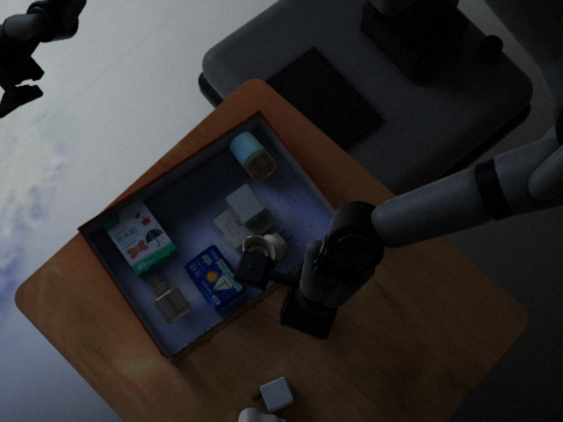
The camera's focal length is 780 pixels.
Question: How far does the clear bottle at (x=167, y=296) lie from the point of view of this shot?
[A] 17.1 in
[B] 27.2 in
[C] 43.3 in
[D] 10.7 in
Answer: [C]

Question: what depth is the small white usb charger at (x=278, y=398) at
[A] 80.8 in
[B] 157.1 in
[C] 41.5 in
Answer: [C]

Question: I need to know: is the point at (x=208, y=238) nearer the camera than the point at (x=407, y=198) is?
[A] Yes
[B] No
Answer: [B]

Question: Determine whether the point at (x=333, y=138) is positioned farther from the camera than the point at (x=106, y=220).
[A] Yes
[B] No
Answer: [A]

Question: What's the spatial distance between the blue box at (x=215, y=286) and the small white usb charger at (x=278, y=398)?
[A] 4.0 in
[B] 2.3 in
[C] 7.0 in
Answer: [C]

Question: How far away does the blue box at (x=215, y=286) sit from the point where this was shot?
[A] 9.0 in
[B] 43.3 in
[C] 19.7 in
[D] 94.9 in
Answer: [B]

